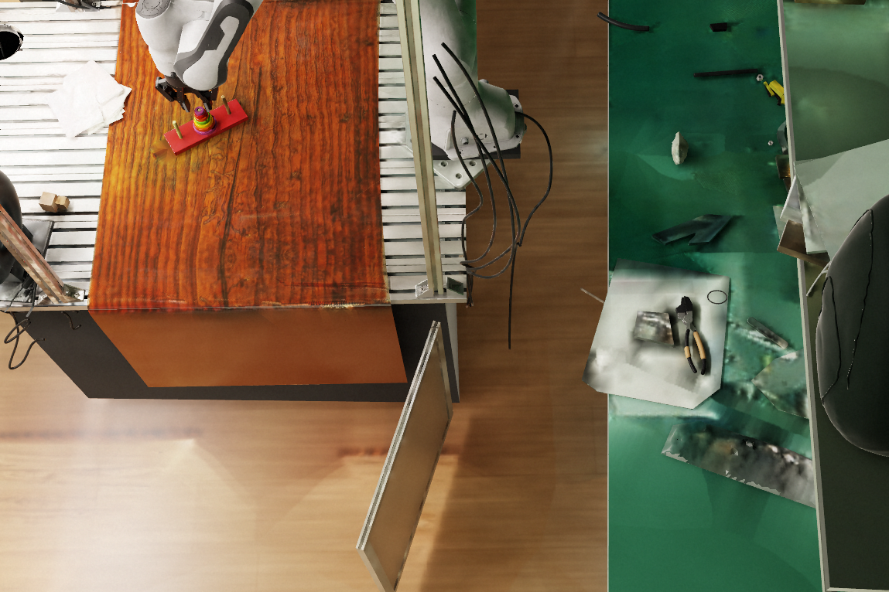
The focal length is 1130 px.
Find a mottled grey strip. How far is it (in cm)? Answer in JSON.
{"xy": [733, 449], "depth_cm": 218.4}
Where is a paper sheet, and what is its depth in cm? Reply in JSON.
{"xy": [678, 386], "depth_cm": 225.3}
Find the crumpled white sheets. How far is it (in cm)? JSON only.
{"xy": [105, 86], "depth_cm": 255.1}
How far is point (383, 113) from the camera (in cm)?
254.8
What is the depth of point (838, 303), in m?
1.801
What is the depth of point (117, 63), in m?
2.602
